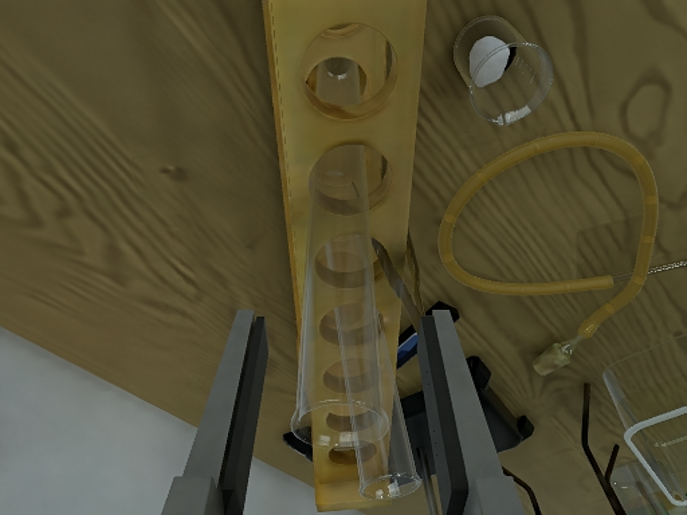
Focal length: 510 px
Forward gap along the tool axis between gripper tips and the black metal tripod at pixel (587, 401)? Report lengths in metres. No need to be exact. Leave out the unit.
0.21

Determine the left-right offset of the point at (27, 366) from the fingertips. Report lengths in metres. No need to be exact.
left by 0.26

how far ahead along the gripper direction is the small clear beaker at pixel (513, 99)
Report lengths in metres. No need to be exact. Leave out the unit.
0.16

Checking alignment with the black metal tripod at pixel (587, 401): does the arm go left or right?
right

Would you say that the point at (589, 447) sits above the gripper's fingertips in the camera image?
no

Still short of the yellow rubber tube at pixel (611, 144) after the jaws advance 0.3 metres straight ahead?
no

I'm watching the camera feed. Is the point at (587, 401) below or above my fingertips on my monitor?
below

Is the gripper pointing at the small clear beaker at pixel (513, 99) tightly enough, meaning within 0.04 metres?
no

